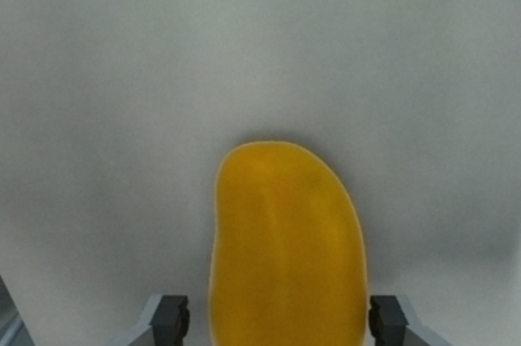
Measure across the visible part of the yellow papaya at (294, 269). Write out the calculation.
Real size ≈ 5.8 cm
Edge pixels: (210, 269), (365, 269)
Size in the image = 365 - 210 = 155 px
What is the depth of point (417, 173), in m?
0.135
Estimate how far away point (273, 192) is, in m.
0.100
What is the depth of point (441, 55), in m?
0.120
